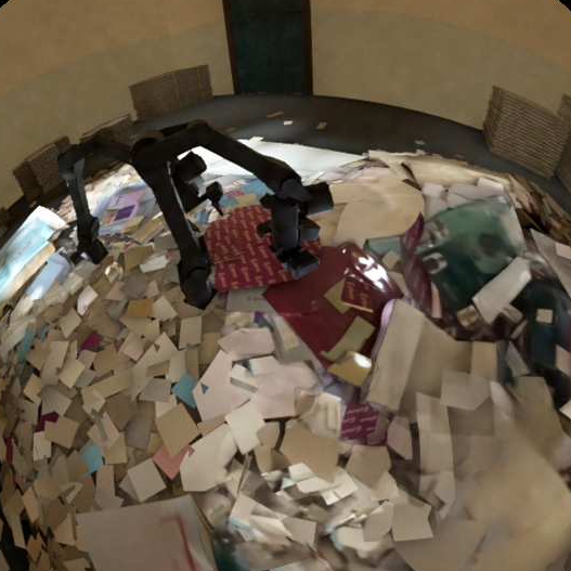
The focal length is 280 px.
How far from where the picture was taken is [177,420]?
0.49 meters

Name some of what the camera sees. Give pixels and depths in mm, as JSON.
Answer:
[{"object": "light blue printed packaging", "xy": [30, 235], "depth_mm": 837}, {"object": "dark red sheet", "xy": [305, 300], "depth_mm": 672}, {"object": "pale blue packaging", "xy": [40, 284], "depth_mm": 790}, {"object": "scrap", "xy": [354, 367], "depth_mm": 561}]

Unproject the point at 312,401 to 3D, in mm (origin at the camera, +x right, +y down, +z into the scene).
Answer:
(54, 227, 515)

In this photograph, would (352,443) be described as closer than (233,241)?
Yes

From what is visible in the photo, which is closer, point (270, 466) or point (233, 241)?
point (270, 466)

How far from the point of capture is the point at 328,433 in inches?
18.61

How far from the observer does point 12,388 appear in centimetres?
54.7

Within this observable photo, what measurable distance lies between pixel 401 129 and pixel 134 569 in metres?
2.63

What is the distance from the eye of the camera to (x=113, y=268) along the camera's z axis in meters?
0.85

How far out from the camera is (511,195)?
31.58 inches

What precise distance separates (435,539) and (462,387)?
1.102 ft

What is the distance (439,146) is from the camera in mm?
1648

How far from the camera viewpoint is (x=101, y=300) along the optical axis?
762 mm

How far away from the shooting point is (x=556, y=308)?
1.920 ft

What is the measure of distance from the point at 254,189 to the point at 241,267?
574 millimetres

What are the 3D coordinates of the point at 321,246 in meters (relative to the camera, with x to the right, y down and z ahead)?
(0.100, -0.110, 0.779)

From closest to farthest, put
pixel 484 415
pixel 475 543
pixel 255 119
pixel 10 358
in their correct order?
pixel 475 543, pixel 484 415, pixel 10 358, pixel 255 119

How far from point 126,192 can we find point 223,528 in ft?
4.56
